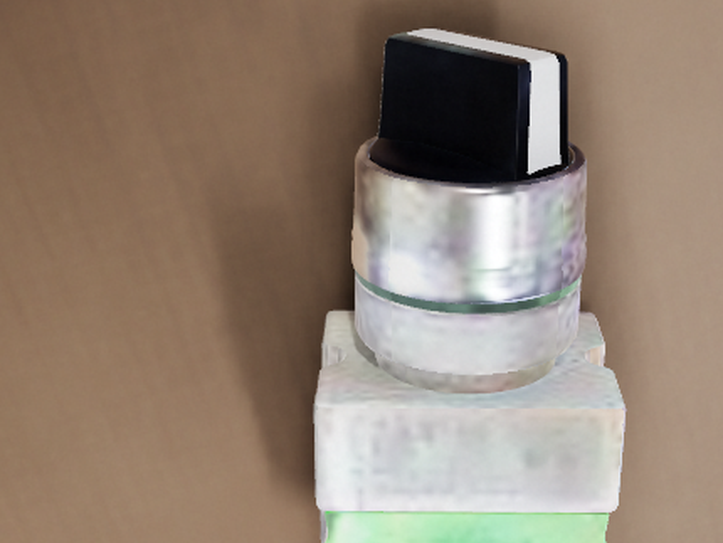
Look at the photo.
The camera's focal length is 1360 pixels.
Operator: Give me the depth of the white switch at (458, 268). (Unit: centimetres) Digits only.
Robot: 15.3
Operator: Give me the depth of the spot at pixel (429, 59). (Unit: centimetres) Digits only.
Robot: 15.8
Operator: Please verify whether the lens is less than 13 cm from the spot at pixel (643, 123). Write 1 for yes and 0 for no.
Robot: 0
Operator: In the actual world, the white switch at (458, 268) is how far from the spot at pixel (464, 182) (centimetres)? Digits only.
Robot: 1.0
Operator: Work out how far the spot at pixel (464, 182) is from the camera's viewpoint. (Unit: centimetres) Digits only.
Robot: 15.2
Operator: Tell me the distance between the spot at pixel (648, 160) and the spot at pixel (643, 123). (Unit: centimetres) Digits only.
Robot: 0.5
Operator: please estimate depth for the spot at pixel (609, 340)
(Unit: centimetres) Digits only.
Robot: 18.8
